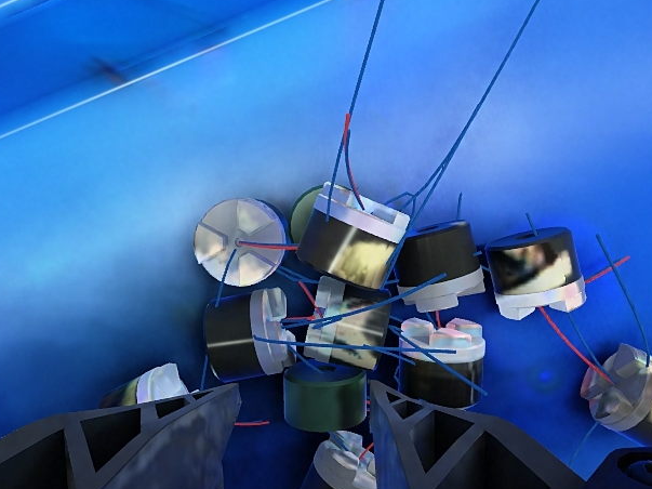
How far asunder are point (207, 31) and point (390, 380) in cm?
9.7

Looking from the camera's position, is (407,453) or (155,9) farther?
(155,9)

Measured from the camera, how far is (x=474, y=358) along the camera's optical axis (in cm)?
11.4

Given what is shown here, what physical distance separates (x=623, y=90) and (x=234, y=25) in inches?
3.77

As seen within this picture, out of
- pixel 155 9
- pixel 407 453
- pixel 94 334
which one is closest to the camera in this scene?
pixel 407 453

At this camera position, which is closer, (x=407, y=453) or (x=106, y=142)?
(x=407, y=453)

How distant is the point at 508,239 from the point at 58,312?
0.114 metres

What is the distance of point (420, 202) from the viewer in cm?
12.9

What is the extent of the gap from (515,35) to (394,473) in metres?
0.107

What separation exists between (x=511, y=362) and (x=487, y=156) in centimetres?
5.3

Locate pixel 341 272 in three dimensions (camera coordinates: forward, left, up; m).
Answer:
(0.101, -0.003, -0.005)

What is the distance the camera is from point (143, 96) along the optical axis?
131 mm

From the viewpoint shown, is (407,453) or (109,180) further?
(109,180)

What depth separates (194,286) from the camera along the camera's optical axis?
134 mm

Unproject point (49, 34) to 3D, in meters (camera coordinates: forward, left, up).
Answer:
(0.111, 0.057, 0.043)

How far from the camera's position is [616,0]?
122 millimetres

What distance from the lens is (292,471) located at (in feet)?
0.450

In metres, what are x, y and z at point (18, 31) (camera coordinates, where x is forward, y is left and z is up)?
(0.108, 0.061, 0.043)

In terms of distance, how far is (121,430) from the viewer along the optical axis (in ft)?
0.254

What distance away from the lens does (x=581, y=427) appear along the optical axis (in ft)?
0.432

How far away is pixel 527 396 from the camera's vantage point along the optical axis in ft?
0.432

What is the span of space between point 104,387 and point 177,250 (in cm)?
4.1

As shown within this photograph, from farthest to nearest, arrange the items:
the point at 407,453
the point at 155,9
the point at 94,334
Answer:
the point at 94,334 > the point at 155,9 > the point at 407,453
